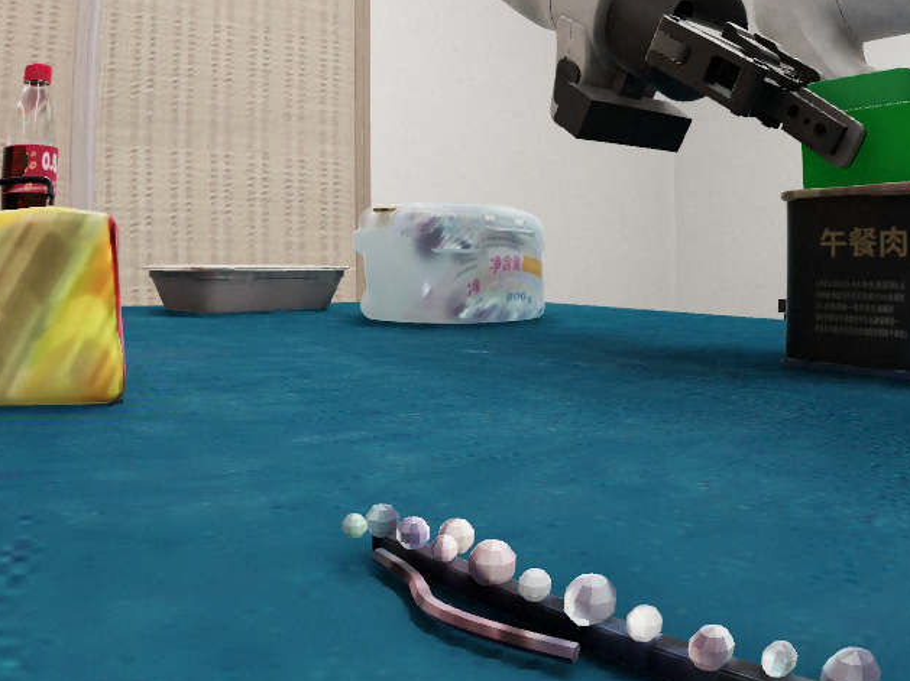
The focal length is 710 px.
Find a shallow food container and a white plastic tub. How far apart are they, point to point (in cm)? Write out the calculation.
Shallow food container: at (294, 295), depth ≈ 68.3 cm
White plastic tub: at (402, 260), depth ≈ 54.3 cm
Difference in the image plane ≈ 11.1 cm
Depth difference = 68.3 - 54.3 = 14.0 cm
Straight-line distance = √(difference in the image plane² + depth difference²) = √(11.1² + 14.0²) = 17.9 cm
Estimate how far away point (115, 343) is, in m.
0.22
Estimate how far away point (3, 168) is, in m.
0.60
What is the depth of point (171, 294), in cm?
65.1
